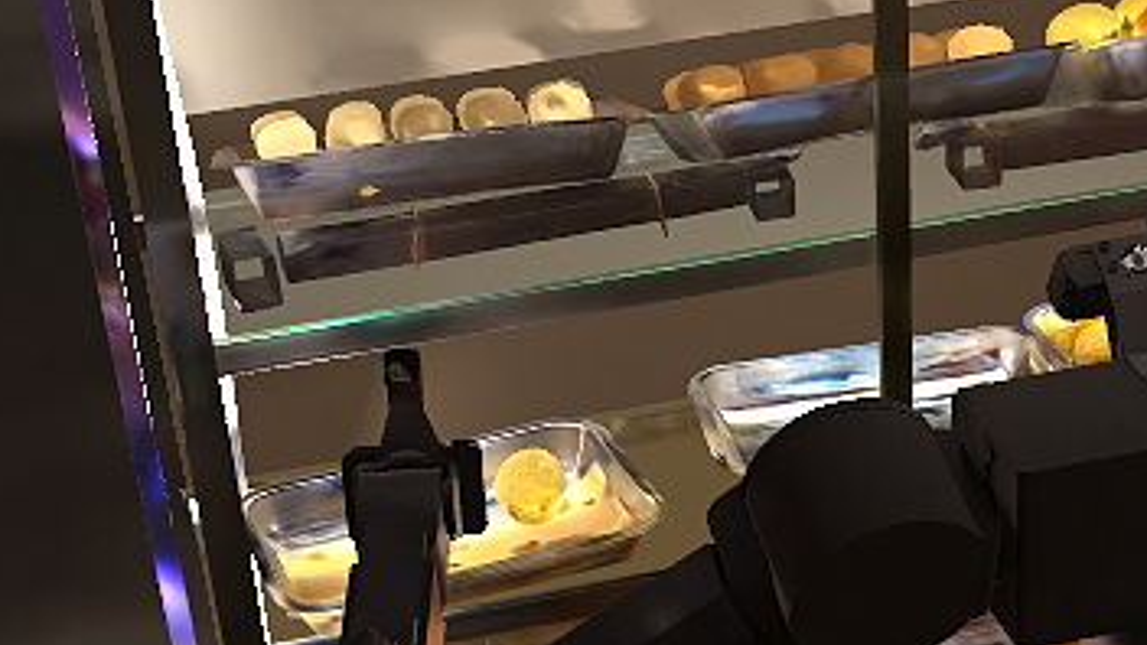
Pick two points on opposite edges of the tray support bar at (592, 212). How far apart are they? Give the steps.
Actual size ≈ 39.0 cm
Opposite edges: (280, 260), (794, 182)
Size in the image = √((794 - 280)² + (260 - 182)²) = 520 px
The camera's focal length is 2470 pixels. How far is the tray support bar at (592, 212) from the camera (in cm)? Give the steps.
Depth = focal length × actual size / size in the image = 2470 × 39.0 / 520 = 185.2 cm
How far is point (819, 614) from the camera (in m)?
1.368
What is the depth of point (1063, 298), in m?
1.459
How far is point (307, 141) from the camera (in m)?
1.765
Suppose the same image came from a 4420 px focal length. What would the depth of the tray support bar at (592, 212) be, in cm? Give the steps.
Depth = focal length × actual size / size in the image = 4420 × 39.0 / 520 = 331.5 cm
